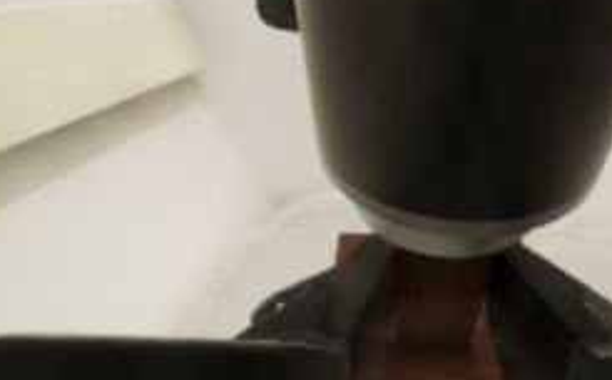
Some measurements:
Find the distance between the spot at <347, 21> and the camera. [mm] Number only. -> 53
Depth of the spot at <187, 326> minus depth of the spot at <26, 113> (mm)? Number only. -> 119
Report the depth value at the spot at <113, 21>. [mm] Number only. -> 725
Find the distance between the spot at <113, 21> and the spot at <170, 242>. [mm] Number only. -> 310
which one is more distant the spot at <170, 242> or the spot at <48, 361> -> spot at <170, 242>
